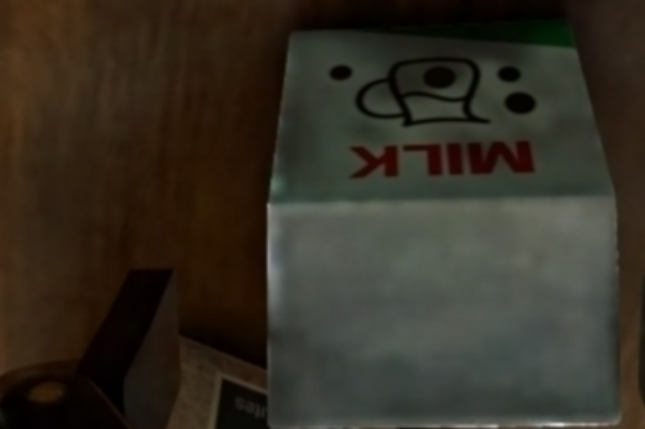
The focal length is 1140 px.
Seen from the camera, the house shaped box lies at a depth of 6.8 in.
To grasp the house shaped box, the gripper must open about 2.0 in.
